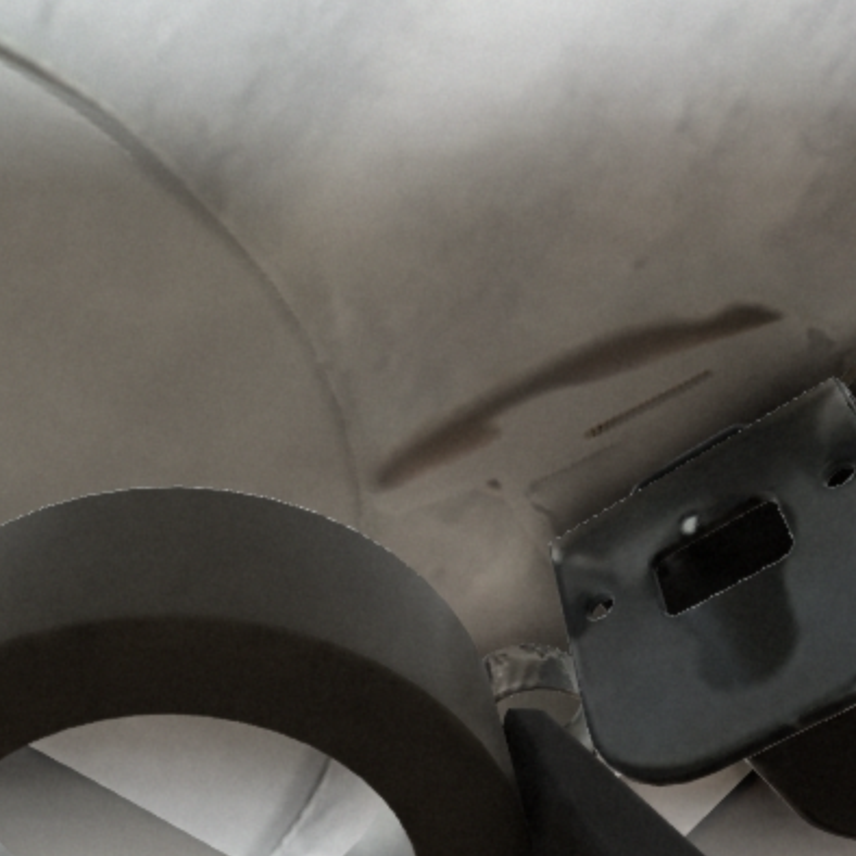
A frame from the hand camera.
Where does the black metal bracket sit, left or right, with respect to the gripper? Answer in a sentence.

Relative to the gripper, the black metal bracket is on the right.

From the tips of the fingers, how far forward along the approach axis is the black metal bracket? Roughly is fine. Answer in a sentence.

The along-axis distance from the fingertips to the black metal bracket works out to 3 centimetres.

